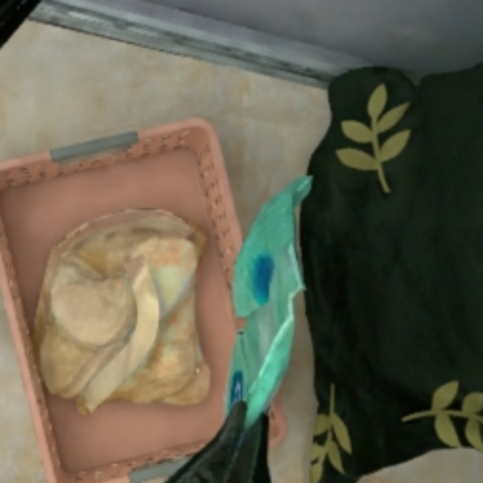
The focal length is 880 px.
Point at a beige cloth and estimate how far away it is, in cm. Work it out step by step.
Position in the image: (136, 306)
Edge pixels: (119, 212), (121, 398)
Apparent size = sqrt((121 - 119)^2 + (398 - 212)^2) = 186 px
True size ≈ 17.1 cm
Distance from the camera = focal length * true size / apparent size = 880 * 17.1 / 186 = 80.9 cm
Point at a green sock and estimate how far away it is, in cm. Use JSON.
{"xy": [273, 243], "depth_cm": 53.0}
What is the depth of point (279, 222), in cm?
52.4
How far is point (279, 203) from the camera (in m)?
0.534
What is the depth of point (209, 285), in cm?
83.5
